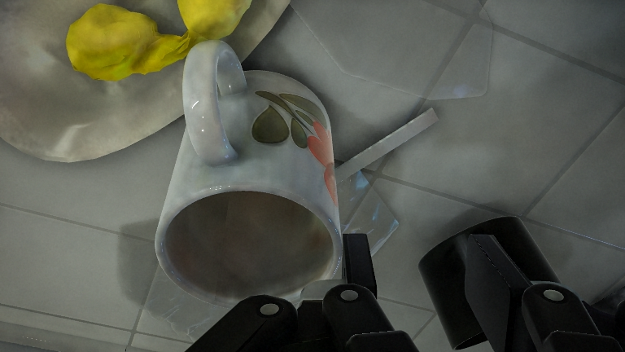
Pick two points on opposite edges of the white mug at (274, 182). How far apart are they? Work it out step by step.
Real size ≈ 7.6 cm
Edges: (174, 166), (336, 193)
Size in the image = √((336 − 174)² + (193 − 166)²) = 164 px
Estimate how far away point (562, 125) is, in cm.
32.3
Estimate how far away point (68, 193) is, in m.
0.346
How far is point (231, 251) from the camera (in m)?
0.290
